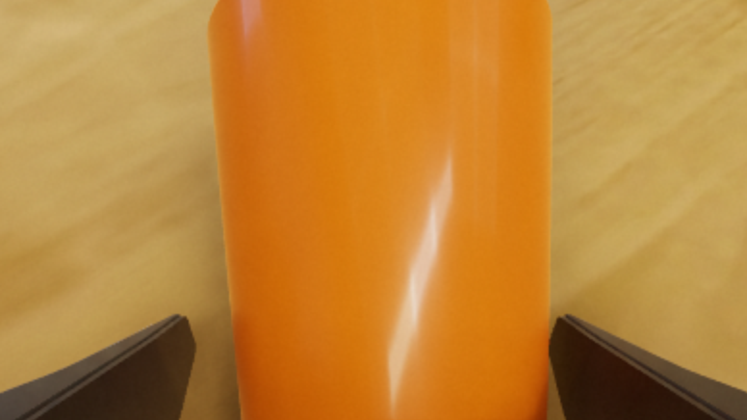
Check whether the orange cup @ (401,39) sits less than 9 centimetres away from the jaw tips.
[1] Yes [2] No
1
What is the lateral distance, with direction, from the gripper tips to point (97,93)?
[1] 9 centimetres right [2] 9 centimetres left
2
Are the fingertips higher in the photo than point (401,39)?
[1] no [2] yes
1
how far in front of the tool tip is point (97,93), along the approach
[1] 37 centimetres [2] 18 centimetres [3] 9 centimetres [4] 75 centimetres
3
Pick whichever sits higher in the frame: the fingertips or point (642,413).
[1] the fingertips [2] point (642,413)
1
